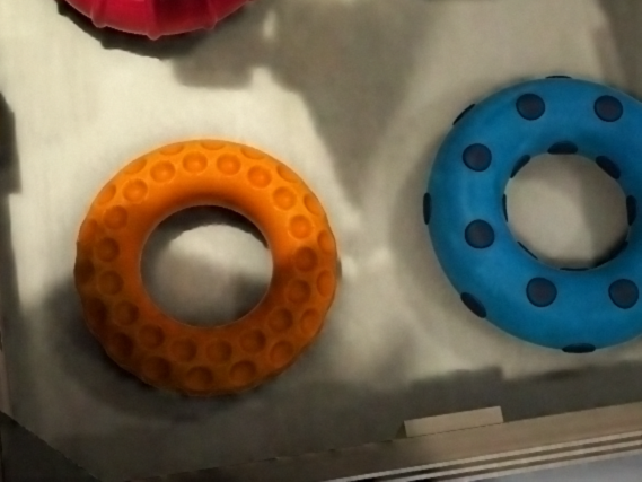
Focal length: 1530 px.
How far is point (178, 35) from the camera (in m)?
0.560
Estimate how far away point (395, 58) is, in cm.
56.1
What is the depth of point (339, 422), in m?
0.509
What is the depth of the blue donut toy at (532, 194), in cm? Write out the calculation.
Real span ≈ 9.2 cm
Edges: (532, 80), (532, 343)
Apparent span = 343 − 80 = 263 px
Distance from the camera = focal length × real span / apparent span = 1530 × 9.2 / 263 = 53.5 cm
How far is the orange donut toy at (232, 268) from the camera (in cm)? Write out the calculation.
Real span ≈ 8.7 cm
Edges: (74, 268), (336, 268)
Apparent span = 336 − 74 = 262 px
Distance from the camera = focal length × real span / apparent span = 1530 × 8.7 / 262 = 50.8 cm
